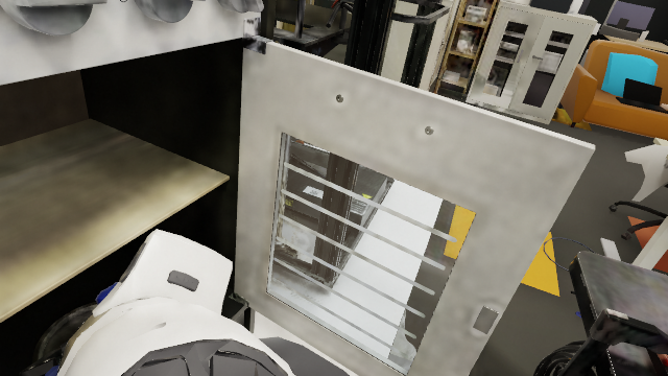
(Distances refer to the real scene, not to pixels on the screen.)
What's the straight distance from pixel (x=511, y=308) over to pixel (x=488, y=248)? Roughly is fine.
Answer:
Roughly 186cm
Straight-line distance, pixel (x=302, y=92) to pixel (x=68, y=194)? Roughly is fine.
Answer:
Roughly 25cm
So how far away from us is pixel (x=511, y=308) in this picture? Roughly is fine.
Answer:
Roughly 194cm
Quick check: how far is pixel (x=12, y=139) from pixel (x=586, y=354)? Roughly is fine.
Answer:
Roughly 66cm
What's the depth of pixel (x=302, y=92) in this frame? Roughly is fine.
Answer:
Roughly 35cm
Could you estimate how far pixel (x=68, y=194) is from the camera? Roughly is fine.
Answer:
Roughly 39cm
